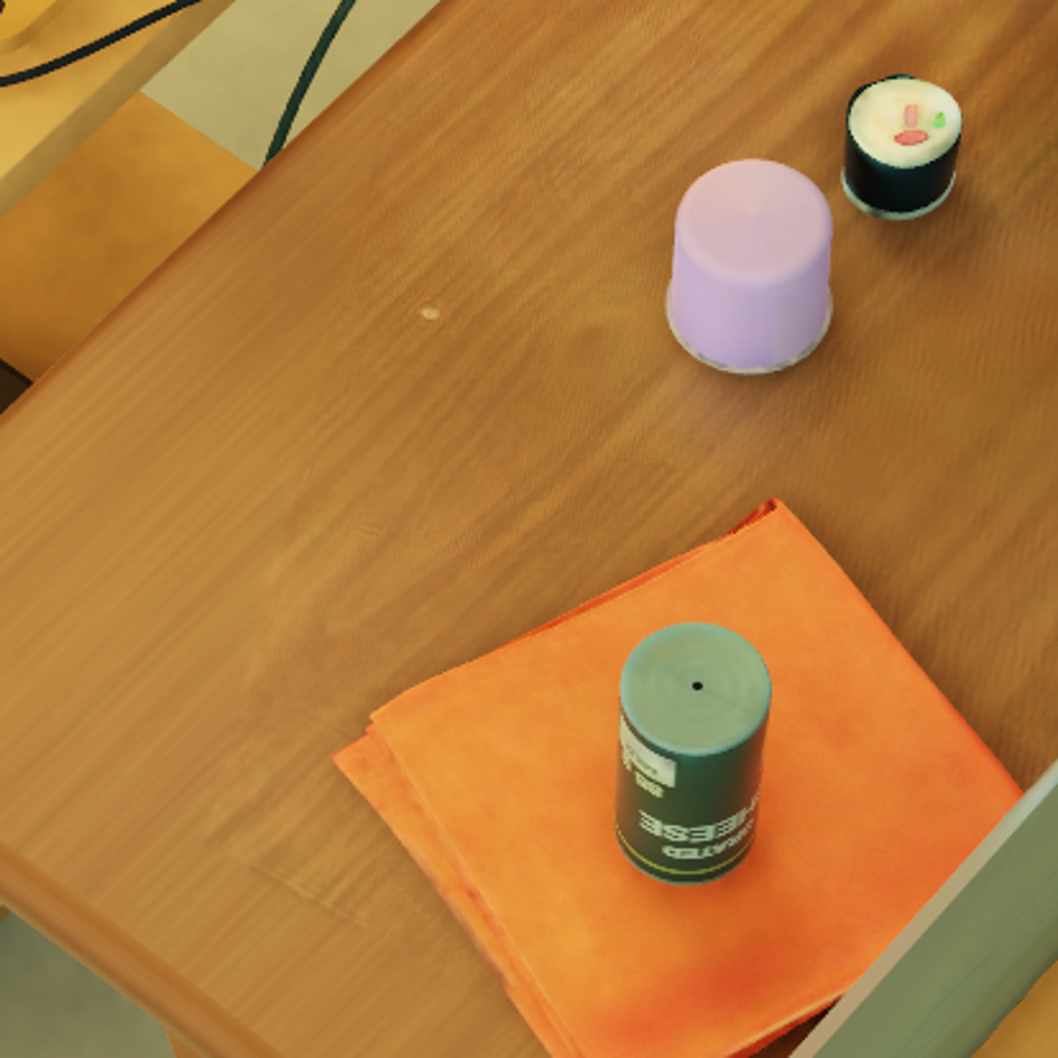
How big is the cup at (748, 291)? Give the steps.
Real span: about 6.3 cm
Opposite edges: (748, 158), (748, 372)
Apparent span = 372 - 158 = 214 px
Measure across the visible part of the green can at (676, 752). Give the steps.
Real span: about 3.9 cm
Opposite edges: (616, 750), (763, 757)
Apparent span = sqrt((763 - 616)^2 + (757 - 750)^2) = 147 px
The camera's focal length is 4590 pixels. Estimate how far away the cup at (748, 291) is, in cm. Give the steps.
Distance from the camera = focal length * real span / apparent span = 4590 * 6.3 / 214 = 135.1 cm
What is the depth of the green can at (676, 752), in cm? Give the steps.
Distance from the camera = focal length * real span / apparent span = 4590 * 3.9 / 147 = 121.8 cm
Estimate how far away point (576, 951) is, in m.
1.258
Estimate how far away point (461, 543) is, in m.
1.333
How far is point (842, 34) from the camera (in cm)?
141.8
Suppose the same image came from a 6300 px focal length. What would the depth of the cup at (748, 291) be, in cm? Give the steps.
Distance from the camera = focal length * real span / apparent span = 6300 * 6.3 / 214 = 185.5 cm
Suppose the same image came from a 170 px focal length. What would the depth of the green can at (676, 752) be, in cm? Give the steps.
Distance from the camera = focal length * real span / apparent span = 170 * 3.9 / 147 = 4.5 cm
